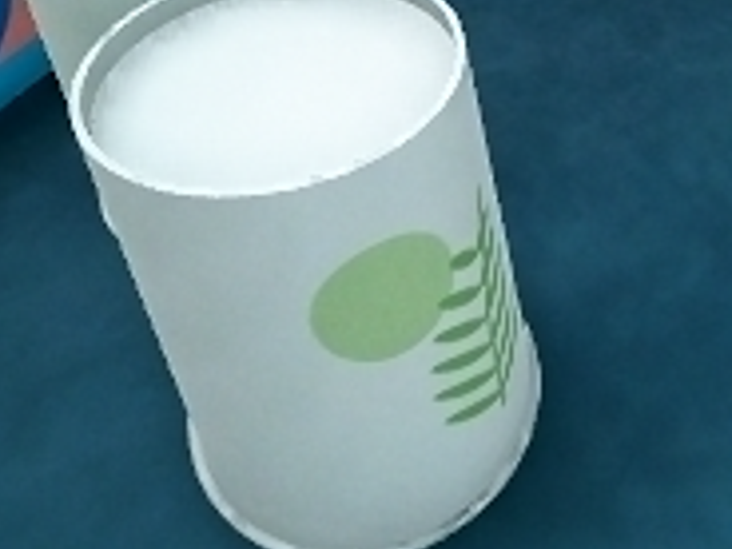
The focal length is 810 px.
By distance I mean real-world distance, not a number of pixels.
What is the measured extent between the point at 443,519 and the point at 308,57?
0.09 metres

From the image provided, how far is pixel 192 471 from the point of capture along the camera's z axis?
176 millimetres

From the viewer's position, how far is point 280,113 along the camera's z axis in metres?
0.11

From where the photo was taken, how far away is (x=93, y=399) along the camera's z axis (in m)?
0.19

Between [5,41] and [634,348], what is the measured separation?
0.595 ft

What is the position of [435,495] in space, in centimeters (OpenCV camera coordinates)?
(1.4, 3.8, 14.9)

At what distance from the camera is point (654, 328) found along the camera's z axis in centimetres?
17.4

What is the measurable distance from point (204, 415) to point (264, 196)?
5.5cm

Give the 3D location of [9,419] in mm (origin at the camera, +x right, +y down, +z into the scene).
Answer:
(-69, 28, 191)

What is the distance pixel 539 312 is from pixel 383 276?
0.268 feet

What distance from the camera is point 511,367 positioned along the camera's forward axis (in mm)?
149

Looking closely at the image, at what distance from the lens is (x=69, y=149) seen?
0.798ft

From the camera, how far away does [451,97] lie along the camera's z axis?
103mm

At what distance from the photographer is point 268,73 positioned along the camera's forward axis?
11.8 cm

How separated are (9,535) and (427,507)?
0.258ft

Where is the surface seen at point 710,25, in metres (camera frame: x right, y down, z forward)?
(0.111, -0.080, 0.236)

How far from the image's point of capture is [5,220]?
0.751ft

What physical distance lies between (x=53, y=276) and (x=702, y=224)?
157mm
